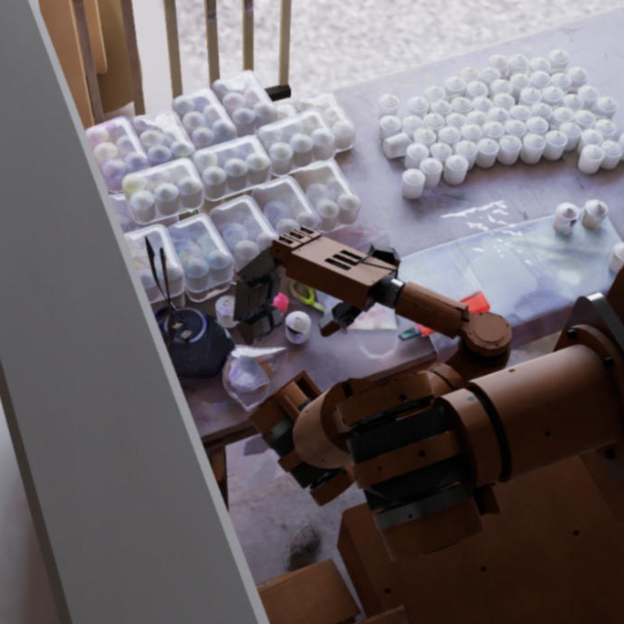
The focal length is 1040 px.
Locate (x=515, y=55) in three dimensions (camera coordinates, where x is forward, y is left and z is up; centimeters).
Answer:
(192.5, -37.8, 47.6)

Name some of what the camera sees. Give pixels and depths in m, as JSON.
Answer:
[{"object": "candle pack", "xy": [330, 184], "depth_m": 1.659}, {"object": "white candle", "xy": [294, 327], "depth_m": 1.572}]

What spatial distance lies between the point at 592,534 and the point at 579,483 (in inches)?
3.91

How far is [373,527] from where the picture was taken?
186.7cm

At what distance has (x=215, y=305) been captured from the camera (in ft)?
5.21

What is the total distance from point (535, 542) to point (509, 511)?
7.1 centimetres

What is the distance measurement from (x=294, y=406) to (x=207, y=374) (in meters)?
0.30

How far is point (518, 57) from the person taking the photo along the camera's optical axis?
1.91 metres

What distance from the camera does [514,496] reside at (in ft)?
6.27

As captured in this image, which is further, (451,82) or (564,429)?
(451,82)

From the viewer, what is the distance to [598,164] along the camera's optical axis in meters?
1.80

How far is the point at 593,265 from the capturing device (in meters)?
1.71

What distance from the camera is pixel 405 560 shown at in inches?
72.29

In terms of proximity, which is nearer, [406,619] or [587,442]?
[587,442]

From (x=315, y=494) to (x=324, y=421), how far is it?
23.1 centimetres

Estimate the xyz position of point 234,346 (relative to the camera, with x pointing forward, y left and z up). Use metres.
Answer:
(1.557, 0.117, -0.051)

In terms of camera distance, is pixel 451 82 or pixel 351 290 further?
pixel 451 82

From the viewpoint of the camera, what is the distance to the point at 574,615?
70.73 inches
